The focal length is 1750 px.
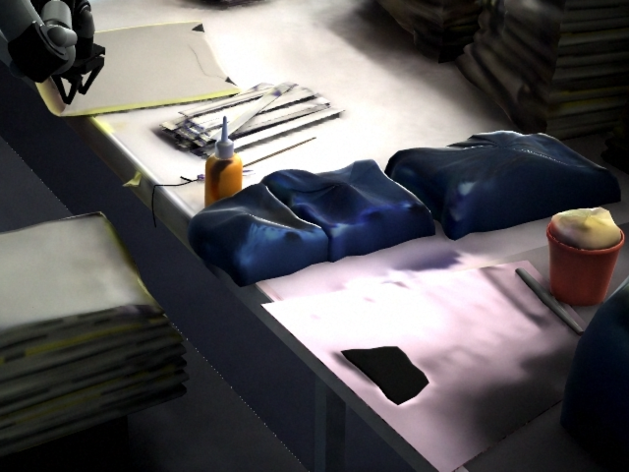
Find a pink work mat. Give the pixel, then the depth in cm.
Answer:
(478,345), 272.6 cm

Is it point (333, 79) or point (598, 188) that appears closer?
point (598, 188)

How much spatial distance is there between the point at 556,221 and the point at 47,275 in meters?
0.912

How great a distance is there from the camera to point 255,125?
3.393 metres

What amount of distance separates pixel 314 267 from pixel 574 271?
1.439 ft

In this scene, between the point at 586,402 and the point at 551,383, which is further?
the point at 551,383

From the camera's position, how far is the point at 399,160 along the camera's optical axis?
10.404 feet

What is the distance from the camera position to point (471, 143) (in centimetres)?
320.1

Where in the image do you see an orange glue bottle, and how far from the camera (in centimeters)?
(217, 188), 306.7 centimeters

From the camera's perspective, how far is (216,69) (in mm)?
3653

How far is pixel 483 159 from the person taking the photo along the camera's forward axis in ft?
10.175

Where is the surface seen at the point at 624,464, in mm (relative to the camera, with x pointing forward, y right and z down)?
(2415, 427, 315)

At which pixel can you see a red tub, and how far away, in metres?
[580,275], 2.798 metres

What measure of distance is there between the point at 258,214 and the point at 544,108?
26.91 inches

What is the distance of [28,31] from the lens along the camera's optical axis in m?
2.901

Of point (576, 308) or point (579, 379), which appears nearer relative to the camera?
point (579, 379)

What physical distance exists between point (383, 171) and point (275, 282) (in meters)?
0.456

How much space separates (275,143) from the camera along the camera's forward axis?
132.46 inches

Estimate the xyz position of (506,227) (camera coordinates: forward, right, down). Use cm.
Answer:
(306.8, 33.6, -1.5)

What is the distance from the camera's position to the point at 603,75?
3.357 m
